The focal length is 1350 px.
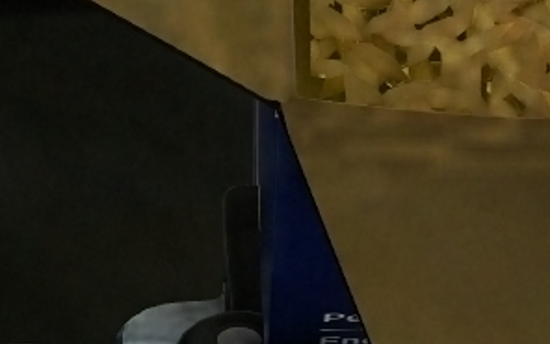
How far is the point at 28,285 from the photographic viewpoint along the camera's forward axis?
1.253 ft

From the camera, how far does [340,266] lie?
0.07 m

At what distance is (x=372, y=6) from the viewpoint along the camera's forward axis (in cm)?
15.0

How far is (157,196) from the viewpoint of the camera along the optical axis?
15.50 inches

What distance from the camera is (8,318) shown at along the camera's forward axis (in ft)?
1.24

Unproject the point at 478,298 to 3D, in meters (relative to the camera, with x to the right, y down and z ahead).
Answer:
(0.011, 0.007, 0.072)

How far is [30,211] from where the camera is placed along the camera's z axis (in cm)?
39.4

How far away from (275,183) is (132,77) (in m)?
0.33

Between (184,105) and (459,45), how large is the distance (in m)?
0.27

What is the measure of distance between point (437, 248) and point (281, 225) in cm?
2.4

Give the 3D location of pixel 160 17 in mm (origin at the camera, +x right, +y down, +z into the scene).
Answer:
(-6, -9, 76)

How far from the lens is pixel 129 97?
1.351ft

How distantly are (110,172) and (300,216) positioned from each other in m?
0.31

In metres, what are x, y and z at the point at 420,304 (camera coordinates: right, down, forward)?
(0.008, 0.007, 0.071)

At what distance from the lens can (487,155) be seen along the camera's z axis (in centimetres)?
8.0

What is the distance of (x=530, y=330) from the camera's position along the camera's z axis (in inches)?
2.77
